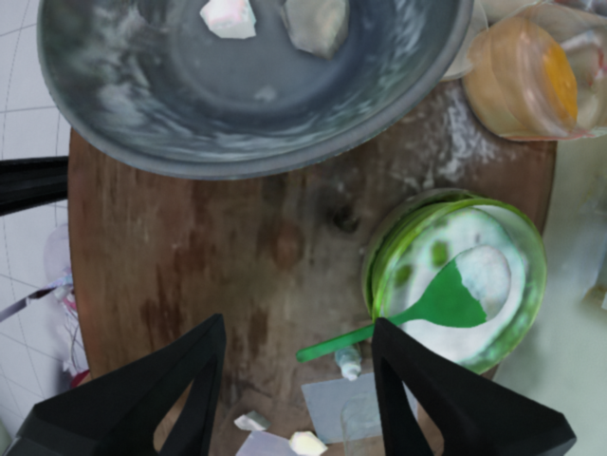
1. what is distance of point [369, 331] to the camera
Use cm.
20.7 centimetres
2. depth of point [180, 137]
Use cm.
15.1 centimetres
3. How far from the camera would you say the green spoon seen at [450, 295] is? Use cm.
23.2 centimetres
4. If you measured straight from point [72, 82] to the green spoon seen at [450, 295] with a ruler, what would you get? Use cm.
28.5 centimetres
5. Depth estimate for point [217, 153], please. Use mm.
141 millimetres
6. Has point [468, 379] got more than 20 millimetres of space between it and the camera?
Yes
